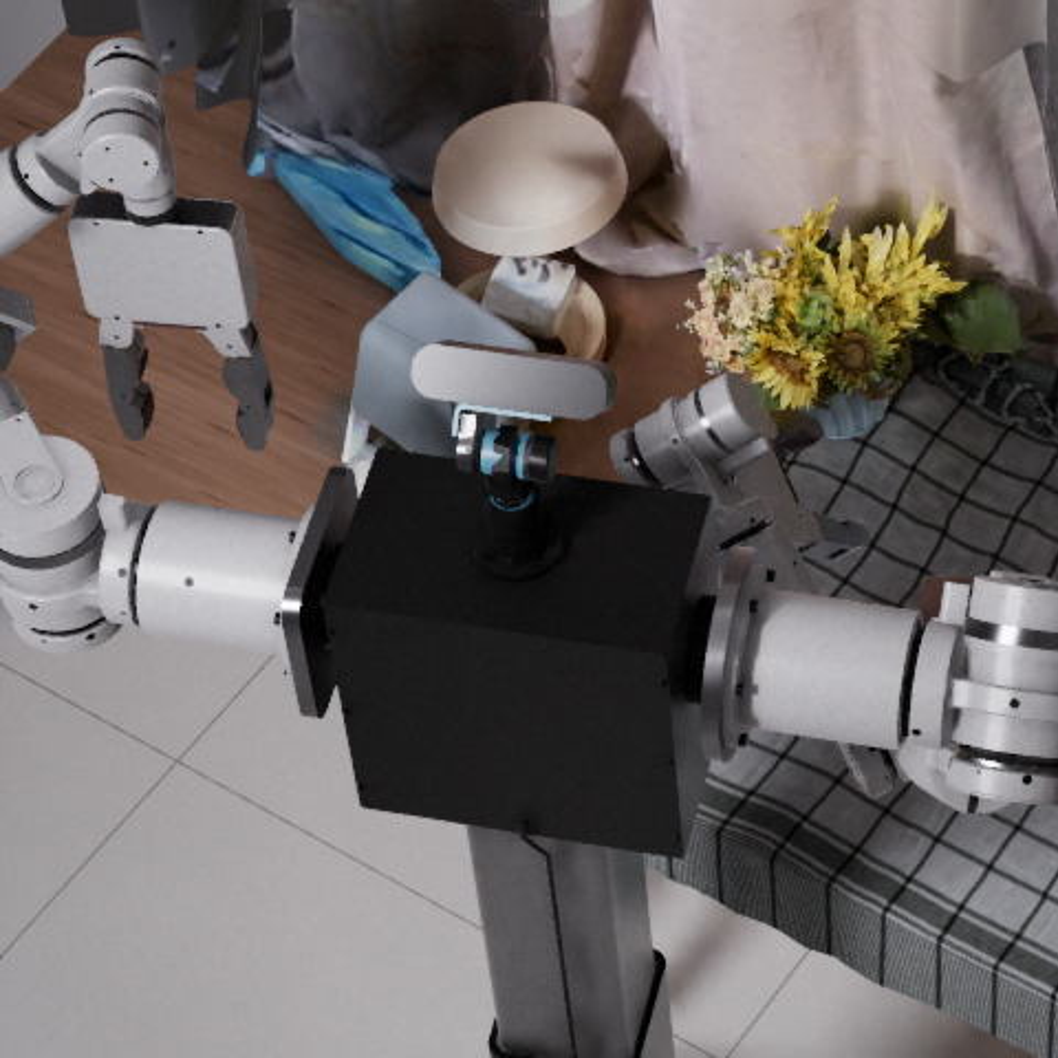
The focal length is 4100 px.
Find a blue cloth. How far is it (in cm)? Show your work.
Position in the image: (333, 199)
Edges: (328, 237), (387, 186)
Size in the image = √((387 - 328)² + (237 - 186)²) = 78 px
Actual size ≈ 8.8 cm
Distance from the camera = focal length × actual size / size in the image = 4100 × 8.8 / 78 = 462.6 cm
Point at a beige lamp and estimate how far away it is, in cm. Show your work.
Position in the image: (538, 153)
Edges: (434, 179), (628, 179)
Size in the image = 628 - 434 = 194 px
Actual size ≈ 19.6 cm
Distance from the camera = focal length × actual size / size in the image = 4100 × 19.6 / 194 = 414.2 cm
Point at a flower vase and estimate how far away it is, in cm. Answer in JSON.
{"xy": [796, 353], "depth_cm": 405.1}
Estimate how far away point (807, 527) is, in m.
3.915
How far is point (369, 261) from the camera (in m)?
4.451
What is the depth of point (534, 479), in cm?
318.4
